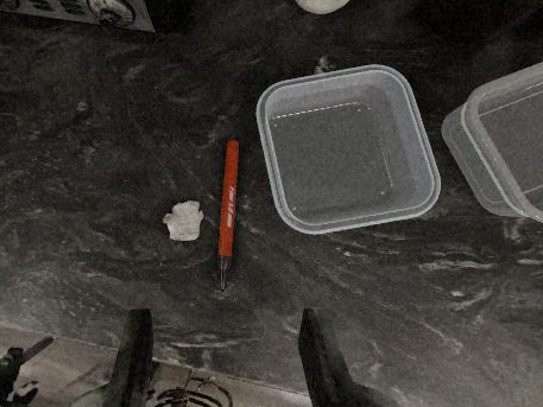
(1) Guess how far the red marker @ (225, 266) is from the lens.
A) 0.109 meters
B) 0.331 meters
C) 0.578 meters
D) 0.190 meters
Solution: B)
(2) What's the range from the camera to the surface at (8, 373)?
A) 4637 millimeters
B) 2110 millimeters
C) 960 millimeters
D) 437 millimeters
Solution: D)
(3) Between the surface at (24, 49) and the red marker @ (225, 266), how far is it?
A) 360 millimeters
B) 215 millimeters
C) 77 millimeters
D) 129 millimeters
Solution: A)
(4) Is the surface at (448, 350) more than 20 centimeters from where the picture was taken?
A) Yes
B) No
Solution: A)
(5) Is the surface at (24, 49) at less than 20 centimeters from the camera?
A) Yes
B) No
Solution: B)
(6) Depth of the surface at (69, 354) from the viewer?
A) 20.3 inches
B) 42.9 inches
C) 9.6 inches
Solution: B)
